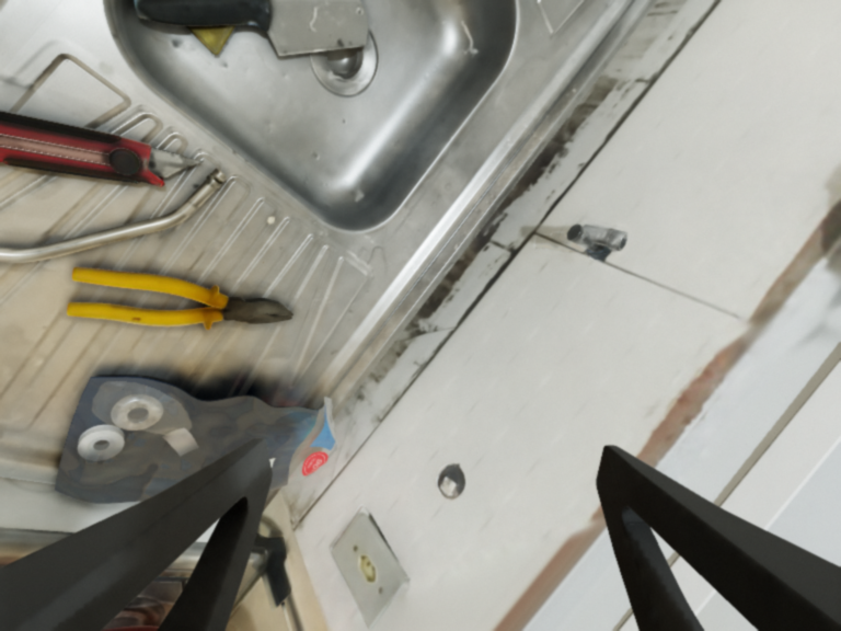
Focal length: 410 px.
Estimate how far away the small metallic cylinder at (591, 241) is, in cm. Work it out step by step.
Actual span: about 6.5 cm
Edges: (567, 237), (622, 247)
Span in pixels = sqrt((622 - 567)^2 + (247 - 237)^2) = 56 px
Distance from the camera = focal length * actual span / span in pixels = 410 * 6.5 / 56 = 47.6 cm
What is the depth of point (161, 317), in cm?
43.8
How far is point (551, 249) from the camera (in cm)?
57.9
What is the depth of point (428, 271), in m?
0.602
